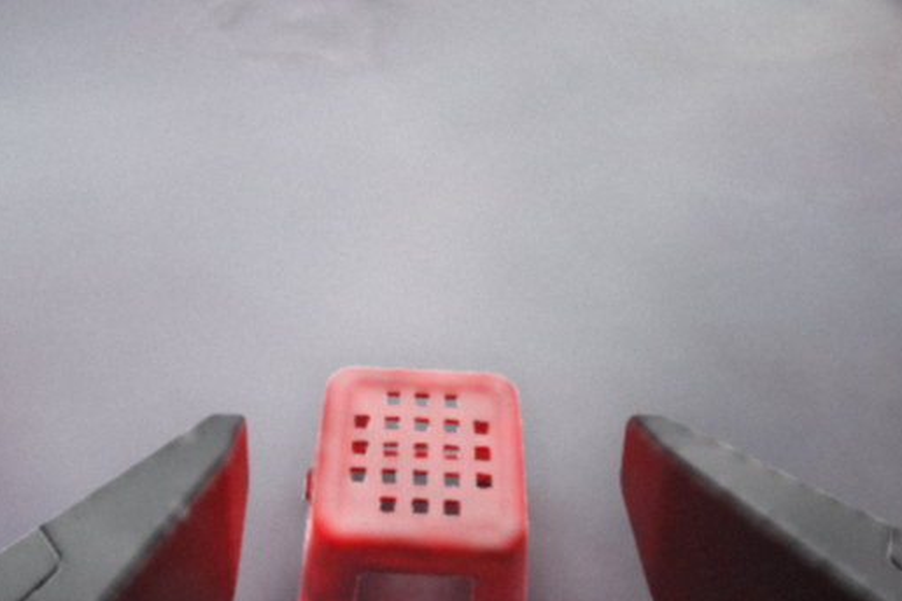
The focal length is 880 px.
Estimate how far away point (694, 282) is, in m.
0.20
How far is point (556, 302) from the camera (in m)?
0.19
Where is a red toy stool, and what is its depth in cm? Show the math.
Position in the image: (328, 552)
Endpoints: (306, 522), (526, 534)
Size in the image = √((526 − 306)² + (534 − 522)²) = 220 px
Physical size ≈ 2.9 cm
Distance = focal length × physical size / size in the image = 880 × 2.9 / 220 = 11.6 cm
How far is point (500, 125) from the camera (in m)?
0.23
